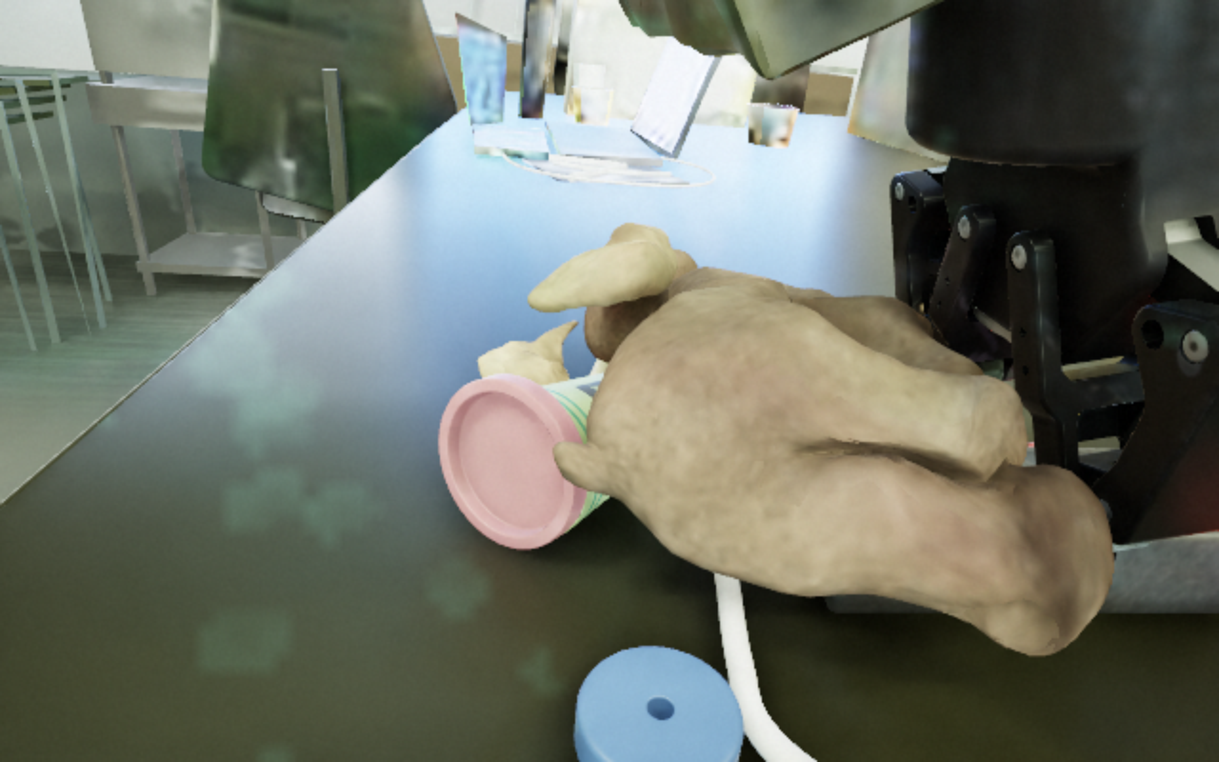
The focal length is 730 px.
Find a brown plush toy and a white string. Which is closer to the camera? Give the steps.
Brown plush toy: pixel (890, 469), depth ≈ 16.8 cm
White string: pixel (728, 587), depth ≈ 19.7 cm
Comparison: 16.8 < 19.7
Closer: brown plush toy
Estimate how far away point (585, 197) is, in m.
0.712
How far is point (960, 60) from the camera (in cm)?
15.3
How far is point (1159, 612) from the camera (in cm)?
21.6
